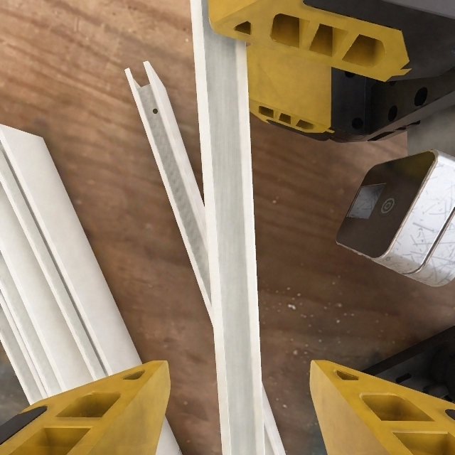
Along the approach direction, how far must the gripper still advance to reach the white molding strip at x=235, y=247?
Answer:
25 mm
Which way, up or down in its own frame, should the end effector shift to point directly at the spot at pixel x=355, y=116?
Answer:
up
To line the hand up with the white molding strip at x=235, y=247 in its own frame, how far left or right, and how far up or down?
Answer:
left: 2 mm and up: 40 mm
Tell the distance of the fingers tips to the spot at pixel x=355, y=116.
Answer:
133 mm
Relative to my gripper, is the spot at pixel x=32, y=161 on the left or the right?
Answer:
left
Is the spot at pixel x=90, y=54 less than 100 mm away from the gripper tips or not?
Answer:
no
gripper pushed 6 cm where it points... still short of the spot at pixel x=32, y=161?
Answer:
yes
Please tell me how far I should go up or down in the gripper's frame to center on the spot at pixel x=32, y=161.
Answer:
up: 81 mm
